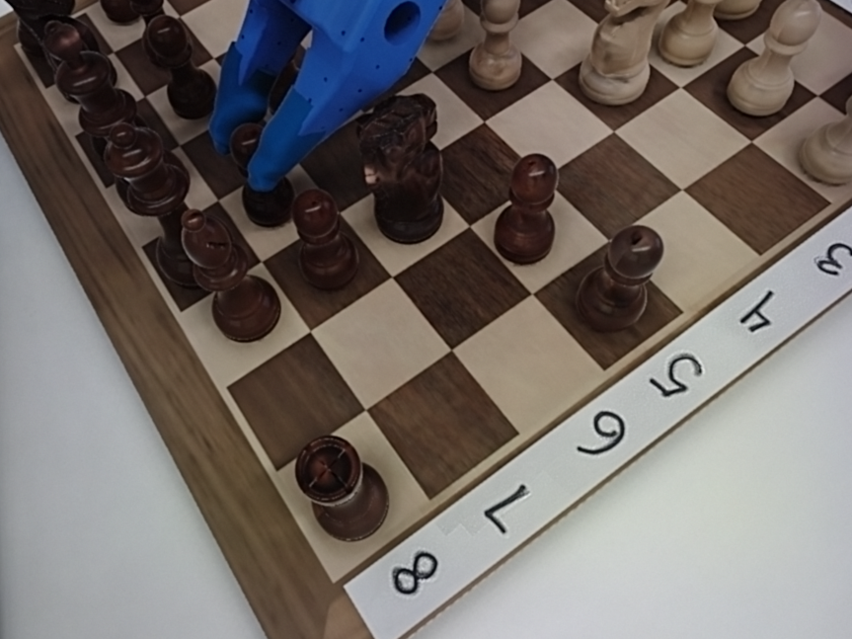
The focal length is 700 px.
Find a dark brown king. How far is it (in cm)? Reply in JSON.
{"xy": [100, 94], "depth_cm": 26.0}
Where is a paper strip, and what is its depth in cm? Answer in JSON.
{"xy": [556, 463], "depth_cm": 24.4}
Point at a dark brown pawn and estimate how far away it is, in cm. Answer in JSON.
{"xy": [517, 227], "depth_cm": 26.9}
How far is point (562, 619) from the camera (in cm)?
23.4
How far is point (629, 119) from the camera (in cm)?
31.2
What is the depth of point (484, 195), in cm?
30.2
